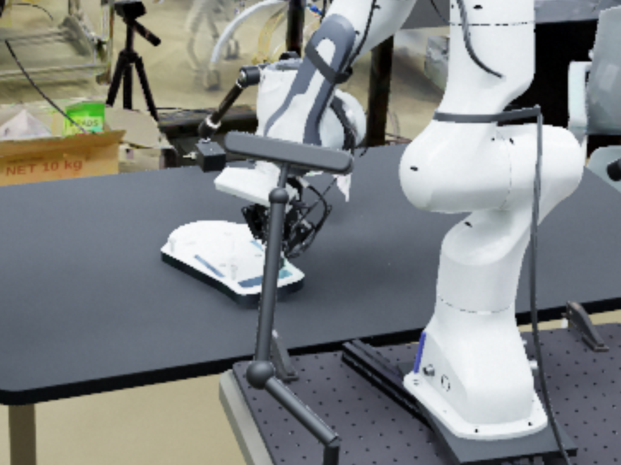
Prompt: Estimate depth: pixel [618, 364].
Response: Close to 7.1 ft.

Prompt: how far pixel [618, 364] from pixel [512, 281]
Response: ~1.1 ft

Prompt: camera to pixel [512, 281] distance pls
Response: The depth is 6.3 ft.

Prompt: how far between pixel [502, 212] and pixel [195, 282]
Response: The distance is about 2.1 ft.

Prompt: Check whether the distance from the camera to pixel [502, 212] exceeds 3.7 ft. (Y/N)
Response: Y

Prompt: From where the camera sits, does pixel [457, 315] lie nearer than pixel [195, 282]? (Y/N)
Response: Y

